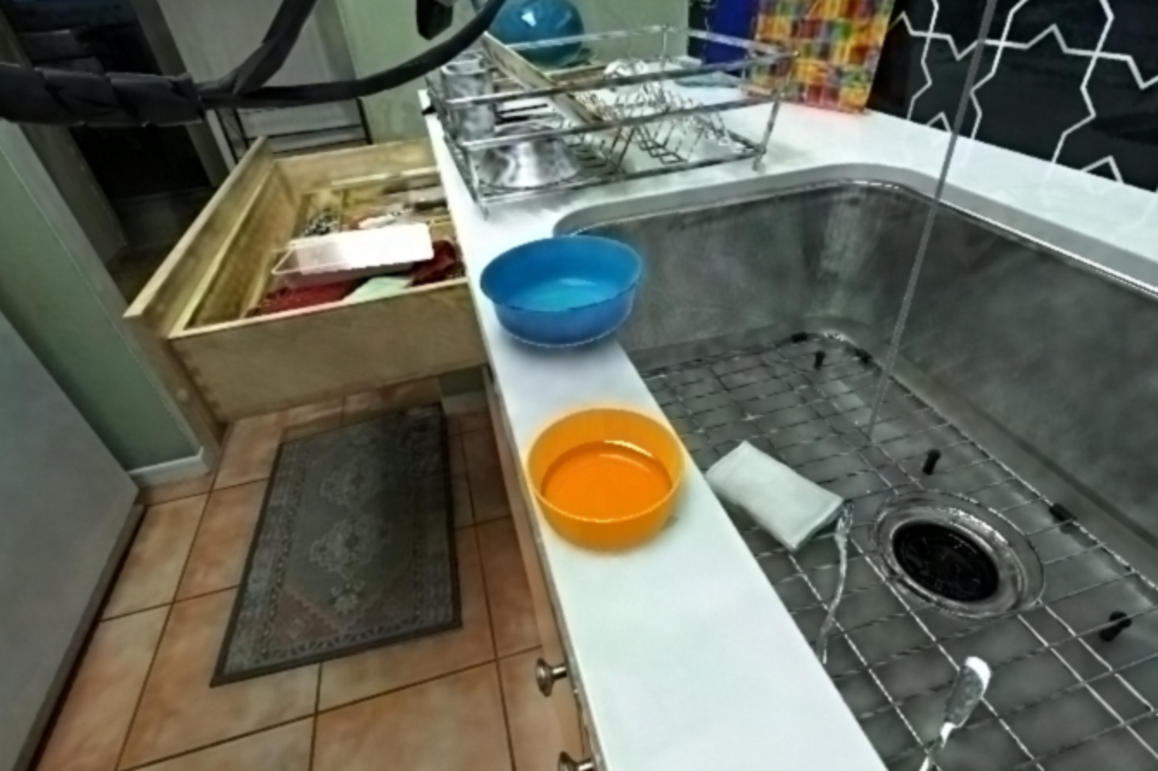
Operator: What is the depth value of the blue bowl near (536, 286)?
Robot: around 18.3 in
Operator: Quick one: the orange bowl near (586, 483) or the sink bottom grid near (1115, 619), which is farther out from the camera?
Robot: the sink bottom grid
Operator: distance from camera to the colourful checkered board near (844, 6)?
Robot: around 31.8 in
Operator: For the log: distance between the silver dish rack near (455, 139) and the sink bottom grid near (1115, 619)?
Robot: around 26.9 in
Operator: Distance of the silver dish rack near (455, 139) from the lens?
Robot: around 22.0 in
